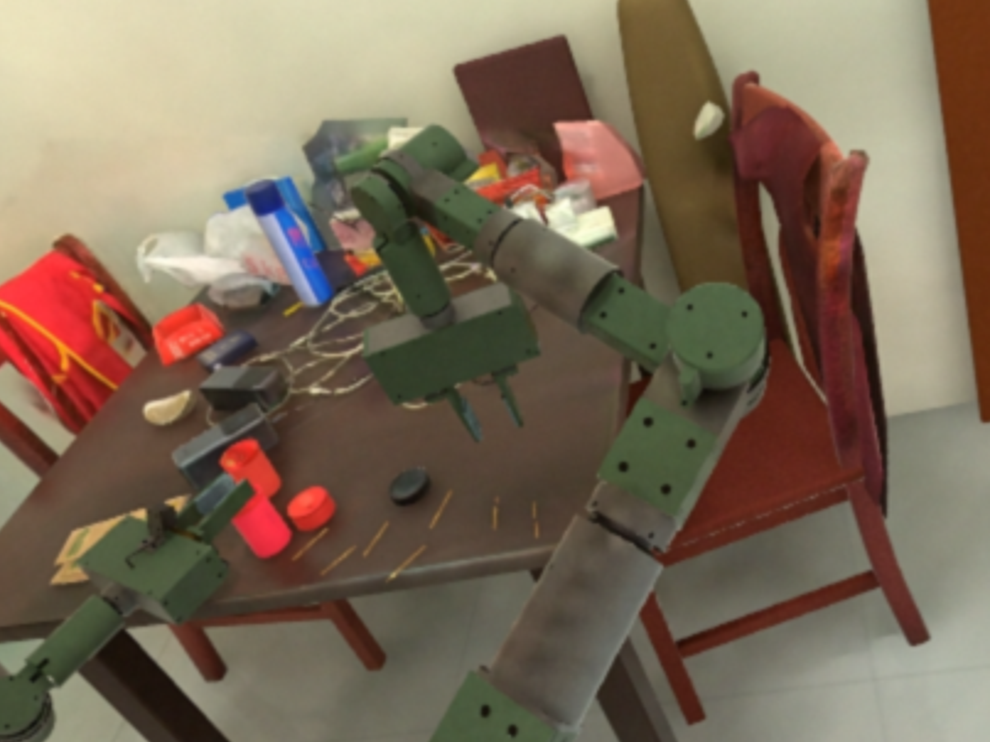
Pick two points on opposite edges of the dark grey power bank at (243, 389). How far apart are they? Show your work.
Physical size ≈ 13.7 cm
Edge pixels: (198, 389), (286, 389)
Size in the image = 286 - 198 = 88 px
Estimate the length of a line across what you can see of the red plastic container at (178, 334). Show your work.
Physical size ≈ 11.1 cm
Edge pixels: (157, 346), (215, 315)
Size in the image = √((215 - 157)² + (346 - 315)²) = 66 px
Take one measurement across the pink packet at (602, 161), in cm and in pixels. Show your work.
Physical size ≈ 14.0 cm
Edge pixels: (594, 120), (610, 196)
Size in the image = √((610 - 594)² + (196 - 120)²) = 78 px
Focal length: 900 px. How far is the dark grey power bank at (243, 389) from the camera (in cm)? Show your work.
Depth = focal length · physical size / size in the image = 900 · 13.7 / 88 = 140.1 cm
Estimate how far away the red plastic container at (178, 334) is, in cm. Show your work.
Depth = focal length · physical size / size in the image = 900 · 11.1 / 66 = 151.4 cm
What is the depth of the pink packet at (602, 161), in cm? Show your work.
Depth = focal length · physical size / size in the image = 900 · 14.0 / 78 = 161.5 cm
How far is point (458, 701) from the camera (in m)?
0.548
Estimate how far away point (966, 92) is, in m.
1.581
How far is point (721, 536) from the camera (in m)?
1.375
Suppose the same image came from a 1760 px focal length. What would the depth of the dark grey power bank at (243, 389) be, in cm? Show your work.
Depth = focal length · physical size / size in the image = 1760 · 13.7 / 88 = 274.0 cm
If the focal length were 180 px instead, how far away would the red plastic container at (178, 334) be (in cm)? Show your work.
Depth = focal length · physical size / size in the image = 180 · 11.1 / 66 = 30.3 cm
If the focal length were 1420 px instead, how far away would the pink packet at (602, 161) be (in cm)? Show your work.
Depth = focal length · physical size / size in the image = 1420 · 14.0 / 78 = 254.9 cm
